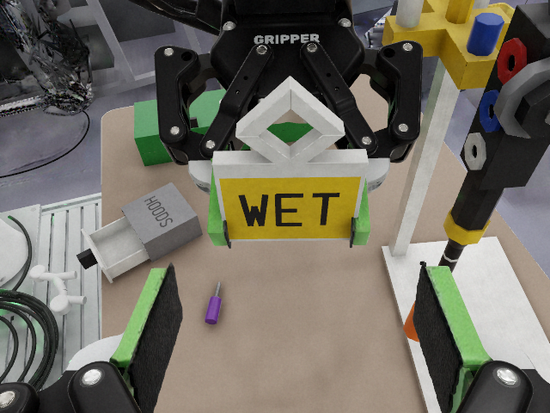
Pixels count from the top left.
shallower of the sign @ <294, 176> and the grey box @ <137, 231>	the sign
shallower of the purple cylinder @ <217, 302> and the point at <466, 87>	the point at <466, 87>
shallower of the point at <89, 400> and the point at <37, 372>	the point at <89, 400>
shallower of the point at <367, 309> and the point at <489, 58>	the point at <489, 58>
shallower of the point at <497, 347> and the point at <274, 349>	the point at <497, 347>
measured distance the purple cylinder @ <217, 302> to the grey box @ <137, 231>	156 mm
